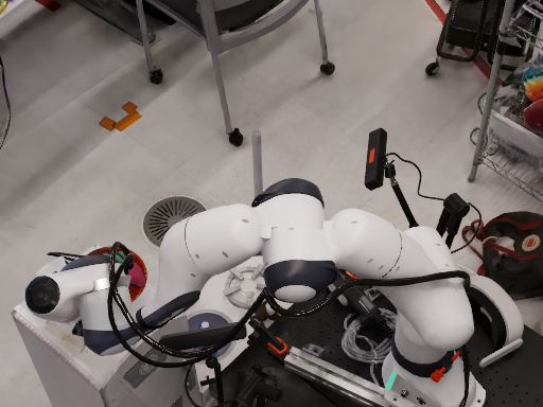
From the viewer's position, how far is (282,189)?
1.700m

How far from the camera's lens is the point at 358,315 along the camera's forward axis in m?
2.296

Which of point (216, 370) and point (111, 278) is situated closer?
point (111, 278)

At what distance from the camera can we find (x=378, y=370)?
7.247 ft

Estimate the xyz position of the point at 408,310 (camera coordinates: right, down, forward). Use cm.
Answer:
(24.5, 19.0, 179.3)

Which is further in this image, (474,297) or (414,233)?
(474,297)

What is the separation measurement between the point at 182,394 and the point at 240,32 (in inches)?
52.42

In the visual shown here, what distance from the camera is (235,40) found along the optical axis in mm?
3312

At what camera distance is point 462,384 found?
2041 millimetres

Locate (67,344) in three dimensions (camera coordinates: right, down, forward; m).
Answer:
(-0.448, 0.310, 2.204)

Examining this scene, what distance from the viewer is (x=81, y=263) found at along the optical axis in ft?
6.000

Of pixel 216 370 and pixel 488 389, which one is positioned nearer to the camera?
pixel 216 370

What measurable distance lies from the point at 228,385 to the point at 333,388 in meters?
0.232

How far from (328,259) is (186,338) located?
439 mm

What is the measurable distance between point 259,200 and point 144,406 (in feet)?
2.678

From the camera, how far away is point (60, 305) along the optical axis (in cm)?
178.6

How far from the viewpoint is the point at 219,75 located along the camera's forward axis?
3.399 m
